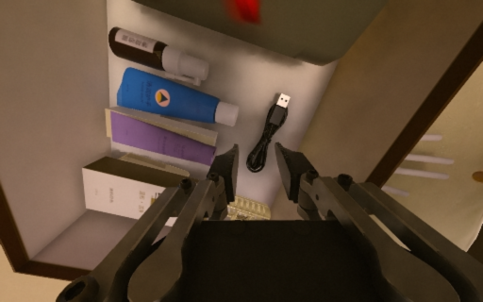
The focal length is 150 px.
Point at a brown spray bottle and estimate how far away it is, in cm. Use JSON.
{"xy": [141, 43], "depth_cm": 14.0}
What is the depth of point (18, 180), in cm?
11.5
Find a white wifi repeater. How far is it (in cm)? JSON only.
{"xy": [443, 175], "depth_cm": 19.5}
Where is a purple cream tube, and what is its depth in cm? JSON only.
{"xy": [158, 138], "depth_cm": 16.1}
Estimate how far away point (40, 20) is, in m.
0.10
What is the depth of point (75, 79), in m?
0.14
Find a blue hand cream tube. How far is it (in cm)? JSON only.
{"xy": [177, 101], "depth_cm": 16.2}
